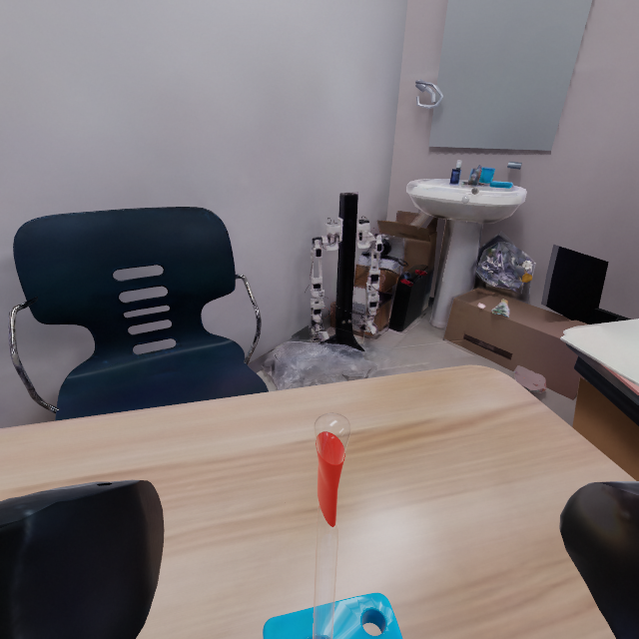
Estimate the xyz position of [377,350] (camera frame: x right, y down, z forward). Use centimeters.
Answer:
(30.2, 16.2, 190.3)

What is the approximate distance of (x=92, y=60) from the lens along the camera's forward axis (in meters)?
0.884

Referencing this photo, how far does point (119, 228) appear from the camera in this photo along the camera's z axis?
861mm

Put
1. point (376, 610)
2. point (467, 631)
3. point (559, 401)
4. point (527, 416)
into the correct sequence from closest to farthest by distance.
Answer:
point (376, 610), point (467, 631), point (527, 416), point (559, 401)

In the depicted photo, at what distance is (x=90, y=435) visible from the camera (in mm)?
322

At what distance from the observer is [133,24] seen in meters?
0.932

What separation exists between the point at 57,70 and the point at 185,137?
342mm

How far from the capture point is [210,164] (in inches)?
48.00

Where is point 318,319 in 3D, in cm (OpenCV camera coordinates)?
(-0.7, 0.2, 168.5)

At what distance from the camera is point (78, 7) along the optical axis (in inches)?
32.92

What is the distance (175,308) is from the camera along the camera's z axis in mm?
979

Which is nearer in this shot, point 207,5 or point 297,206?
point 207,5

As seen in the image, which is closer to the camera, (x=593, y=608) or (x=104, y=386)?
(x=593, y=608)

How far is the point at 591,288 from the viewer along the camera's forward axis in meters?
1.639

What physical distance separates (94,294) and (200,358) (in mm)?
298

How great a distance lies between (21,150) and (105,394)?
58.1cm

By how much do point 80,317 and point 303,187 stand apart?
1.068 meters
